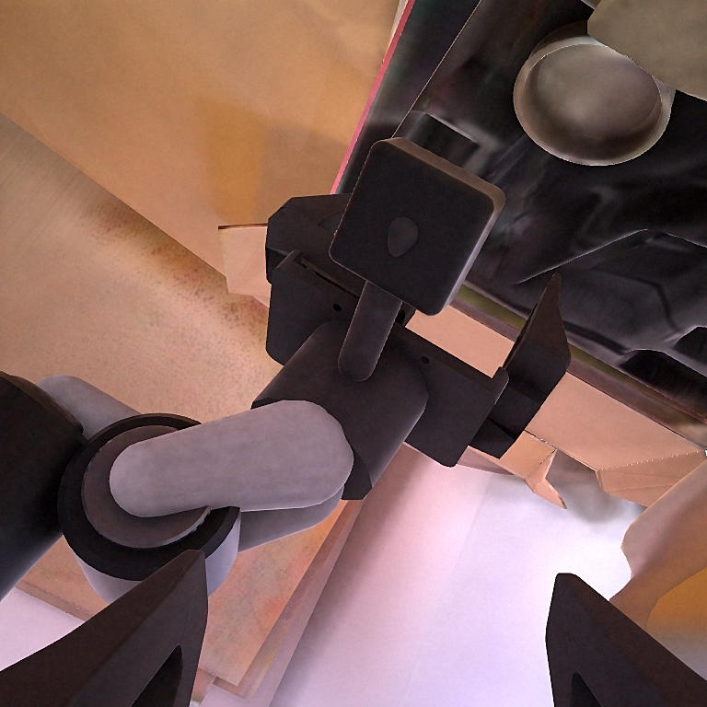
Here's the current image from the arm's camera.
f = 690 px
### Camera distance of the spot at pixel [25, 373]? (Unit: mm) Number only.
950

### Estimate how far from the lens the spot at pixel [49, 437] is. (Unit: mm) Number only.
225

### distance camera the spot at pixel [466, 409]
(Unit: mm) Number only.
270

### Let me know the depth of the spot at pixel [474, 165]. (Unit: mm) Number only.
427

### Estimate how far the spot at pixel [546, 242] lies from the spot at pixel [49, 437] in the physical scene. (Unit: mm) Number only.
358

